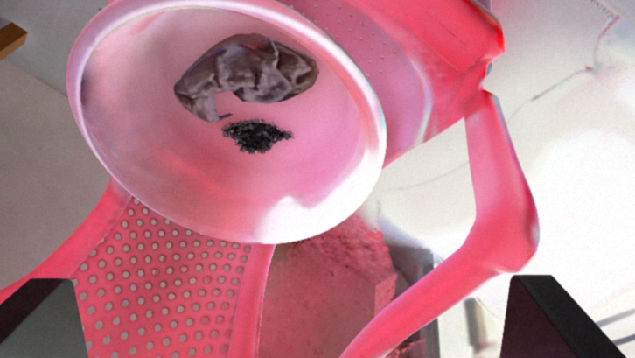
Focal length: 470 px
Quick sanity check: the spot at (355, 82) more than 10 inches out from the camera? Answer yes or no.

yes

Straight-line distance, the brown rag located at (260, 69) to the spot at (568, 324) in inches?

19.1 inches

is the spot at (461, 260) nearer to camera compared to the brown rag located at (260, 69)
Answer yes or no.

yes

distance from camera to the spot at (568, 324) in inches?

2.7 inches

